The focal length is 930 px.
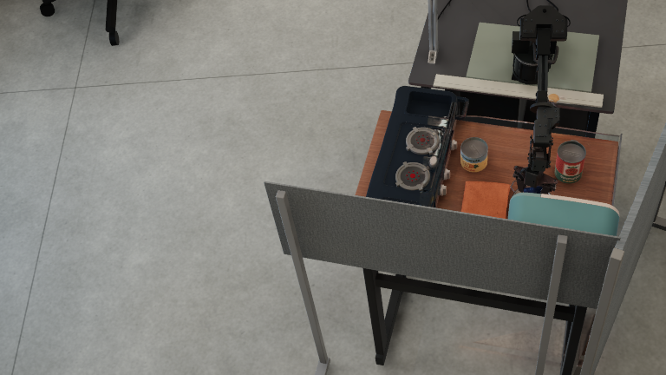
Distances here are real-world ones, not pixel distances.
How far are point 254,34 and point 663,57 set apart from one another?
1.514 m

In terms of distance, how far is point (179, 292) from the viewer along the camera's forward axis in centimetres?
293.0

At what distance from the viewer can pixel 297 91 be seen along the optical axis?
11.089 ft

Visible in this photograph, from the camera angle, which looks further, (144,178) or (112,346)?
(144,178)

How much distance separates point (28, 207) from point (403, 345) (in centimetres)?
140.2

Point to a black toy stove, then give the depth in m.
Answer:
(417, 167), 2.213 m

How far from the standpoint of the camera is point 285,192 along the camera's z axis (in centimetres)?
204.3

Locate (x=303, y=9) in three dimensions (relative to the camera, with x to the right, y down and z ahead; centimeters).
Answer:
(-11.4, -69.6, 363.0)

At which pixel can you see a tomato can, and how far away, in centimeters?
(571, 161), 214.0 centimeters

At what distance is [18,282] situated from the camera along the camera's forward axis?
3.016 metres

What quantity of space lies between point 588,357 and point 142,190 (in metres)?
1.648

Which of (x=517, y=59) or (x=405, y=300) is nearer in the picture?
(x=517, y=59)

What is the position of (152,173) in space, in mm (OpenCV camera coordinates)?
(-631, -50, 3227)

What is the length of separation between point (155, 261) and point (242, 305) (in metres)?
0.347

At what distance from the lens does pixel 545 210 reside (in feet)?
6.483

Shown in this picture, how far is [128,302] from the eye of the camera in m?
2.927

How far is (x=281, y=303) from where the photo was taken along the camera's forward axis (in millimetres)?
2867

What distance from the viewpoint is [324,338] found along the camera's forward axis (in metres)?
2.781

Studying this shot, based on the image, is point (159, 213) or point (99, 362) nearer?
point (99, 362)
